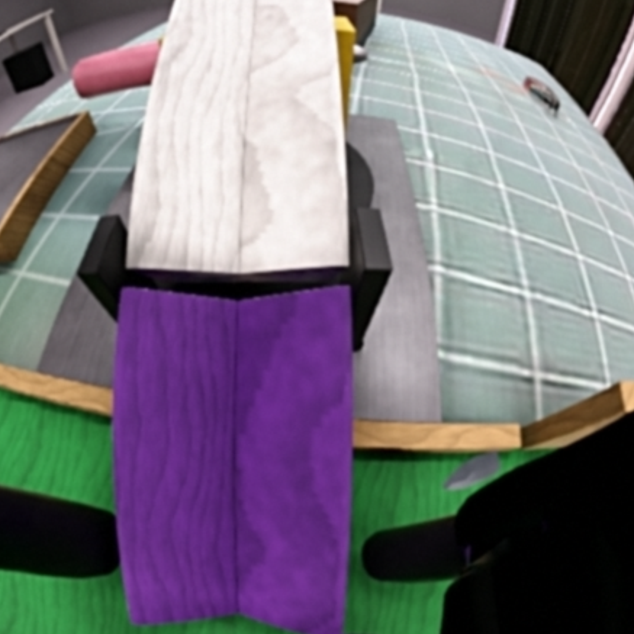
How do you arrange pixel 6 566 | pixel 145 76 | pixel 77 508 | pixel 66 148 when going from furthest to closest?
1. pixel 66 148
2. pixel 145 76
3. pixel 77 508
4. pixel 6 566

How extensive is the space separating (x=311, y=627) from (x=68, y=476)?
88 mm

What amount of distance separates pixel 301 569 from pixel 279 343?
0.181 feet

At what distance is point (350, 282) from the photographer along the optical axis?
83 mm

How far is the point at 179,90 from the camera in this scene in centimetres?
7.9

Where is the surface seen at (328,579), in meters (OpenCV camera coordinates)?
(0.004, 0.059, 0.062)

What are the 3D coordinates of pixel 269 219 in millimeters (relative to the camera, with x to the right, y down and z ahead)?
(-12, -25, 86)

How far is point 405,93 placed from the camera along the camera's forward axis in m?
0.229

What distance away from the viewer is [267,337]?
0.081 metres

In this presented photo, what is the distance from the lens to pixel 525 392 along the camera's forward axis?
115 mm

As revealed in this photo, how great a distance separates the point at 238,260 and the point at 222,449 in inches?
1.93

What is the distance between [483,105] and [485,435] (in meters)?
0.281

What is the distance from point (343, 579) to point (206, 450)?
0.045m

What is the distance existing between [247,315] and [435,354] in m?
0.063

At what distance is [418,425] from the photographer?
9.7 centimetres

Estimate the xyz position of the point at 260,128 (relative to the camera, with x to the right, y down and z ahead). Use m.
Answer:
(-0.015, -0.055, 0.089)

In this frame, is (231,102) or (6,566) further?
(231,102)

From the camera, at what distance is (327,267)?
0.267 feet

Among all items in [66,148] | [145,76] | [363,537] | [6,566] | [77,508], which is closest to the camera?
[6,566]

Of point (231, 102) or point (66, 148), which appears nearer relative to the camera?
point (231, 102)

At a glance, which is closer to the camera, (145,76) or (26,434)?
(26,434)

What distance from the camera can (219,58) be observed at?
0.281ft

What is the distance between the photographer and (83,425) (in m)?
0.093
